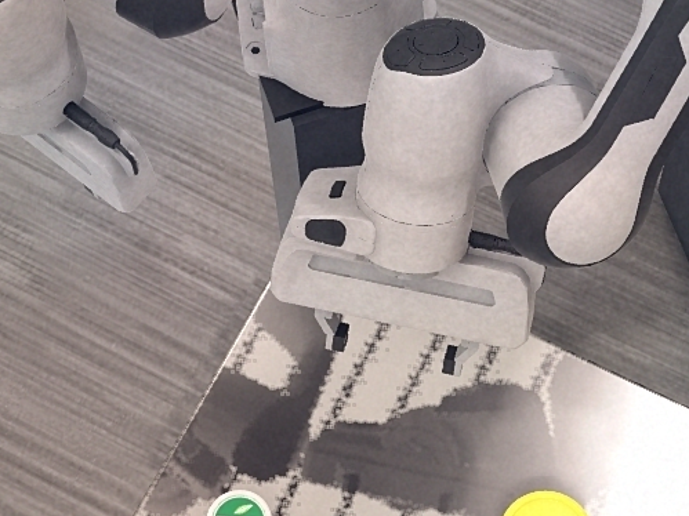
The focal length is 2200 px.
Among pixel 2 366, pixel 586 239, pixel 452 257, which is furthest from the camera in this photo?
pixel 2 366

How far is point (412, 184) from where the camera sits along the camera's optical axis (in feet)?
5.12

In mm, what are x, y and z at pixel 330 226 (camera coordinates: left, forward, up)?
(10, 1614, 23)

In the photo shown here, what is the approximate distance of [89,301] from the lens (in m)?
2.81

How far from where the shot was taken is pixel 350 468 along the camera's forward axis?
1.88 meters

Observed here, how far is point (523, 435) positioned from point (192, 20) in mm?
584

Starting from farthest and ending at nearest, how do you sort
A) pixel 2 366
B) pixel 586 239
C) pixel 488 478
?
pixel 2 366 > pixel 488 478 > pixel 586 239

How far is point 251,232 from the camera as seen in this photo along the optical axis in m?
2.84

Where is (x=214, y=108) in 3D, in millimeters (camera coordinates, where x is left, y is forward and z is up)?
(171, 2914, 198)

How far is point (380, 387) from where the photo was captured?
191.2 cm

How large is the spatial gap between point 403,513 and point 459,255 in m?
0.33

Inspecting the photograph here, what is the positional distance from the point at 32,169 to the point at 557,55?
1413mm

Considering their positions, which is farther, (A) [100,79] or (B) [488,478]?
(A) [100,79]

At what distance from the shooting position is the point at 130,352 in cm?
278.5

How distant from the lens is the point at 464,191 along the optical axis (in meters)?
1.59

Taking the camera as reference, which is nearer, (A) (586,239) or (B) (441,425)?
(A) (586,239)

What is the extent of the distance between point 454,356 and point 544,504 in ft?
0.45

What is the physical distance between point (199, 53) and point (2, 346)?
0.48 meters

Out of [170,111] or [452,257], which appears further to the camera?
[170,111]

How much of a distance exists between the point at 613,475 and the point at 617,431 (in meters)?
0.04

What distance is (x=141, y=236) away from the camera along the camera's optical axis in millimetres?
2846

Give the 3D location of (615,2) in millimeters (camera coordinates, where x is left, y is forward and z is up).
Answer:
(-364, 2959, 345)

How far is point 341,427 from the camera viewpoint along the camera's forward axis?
1.90 metres
